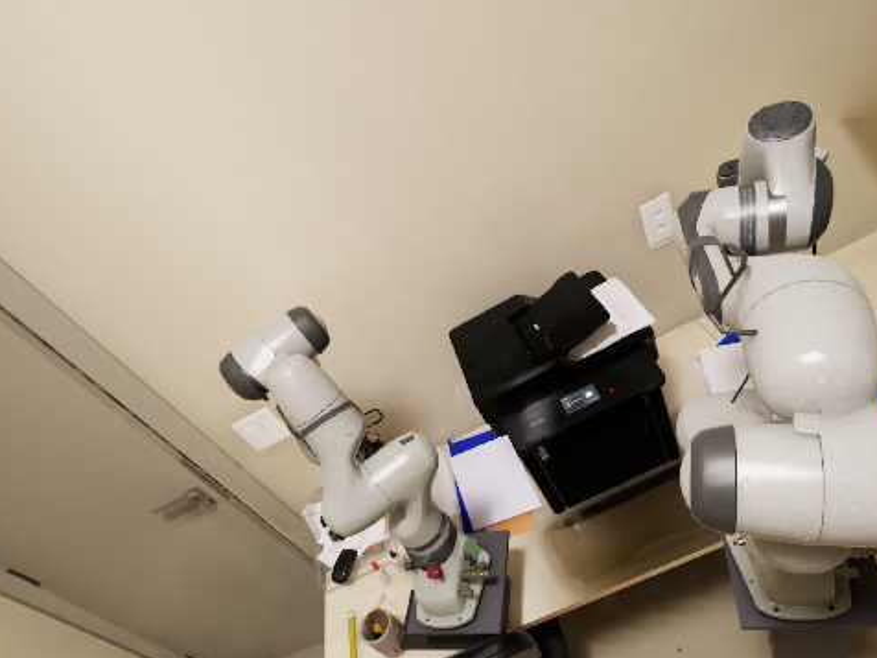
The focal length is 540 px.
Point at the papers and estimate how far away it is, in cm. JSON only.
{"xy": [358, 540], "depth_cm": 167.5}
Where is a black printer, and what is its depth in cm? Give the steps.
Location: (629, 432)
Endpoints: (531, 296), (617, 484)
Apparent span = √((617 - 531)² + (484 - 296)²) = 207 px
Real span ≈ 53.5 cm
Depth = focal length · real span / apparent span = 540 · 53.5 / 207 = 139.6 cm
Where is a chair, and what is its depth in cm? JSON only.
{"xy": [544, 657], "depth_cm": 151.3}
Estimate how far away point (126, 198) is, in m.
1.217
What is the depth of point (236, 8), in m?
1.049
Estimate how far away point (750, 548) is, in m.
0.936
